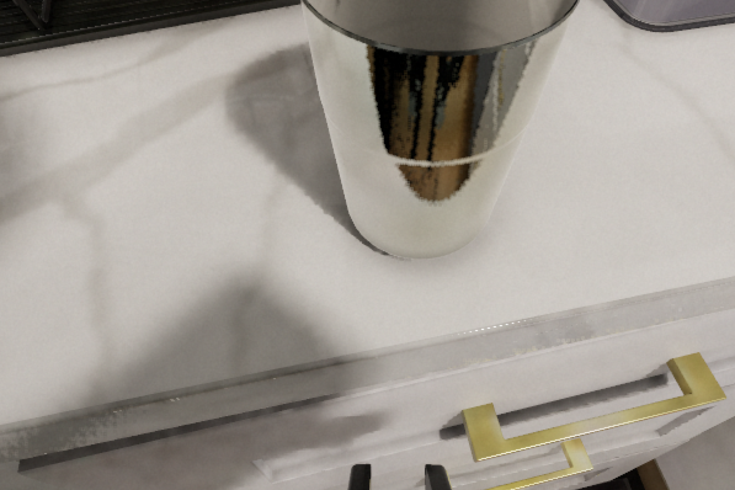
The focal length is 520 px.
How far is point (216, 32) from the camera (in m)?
0.269
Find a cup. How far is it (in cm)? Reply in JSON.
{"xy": [411, 25], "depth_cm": 17.3}
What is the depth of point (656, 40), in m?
0.267
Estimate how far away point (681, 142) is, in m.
0.223
